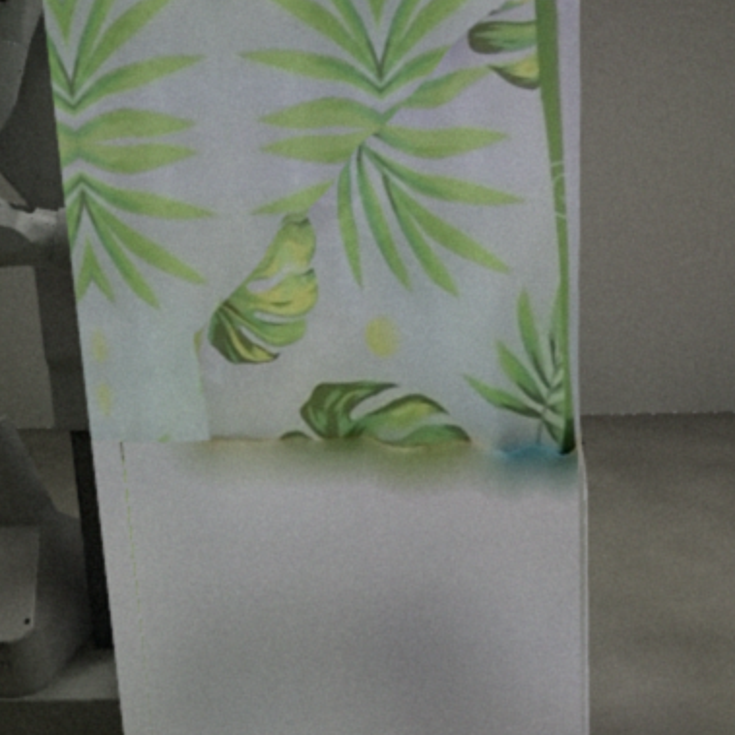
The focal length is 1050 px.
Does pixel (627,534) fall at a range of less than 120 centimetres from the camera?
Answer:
no
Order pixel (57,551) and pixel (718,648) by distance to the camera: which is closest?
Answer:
pixel (57,551)
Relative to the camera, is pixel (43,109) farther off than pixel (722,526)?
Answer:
no
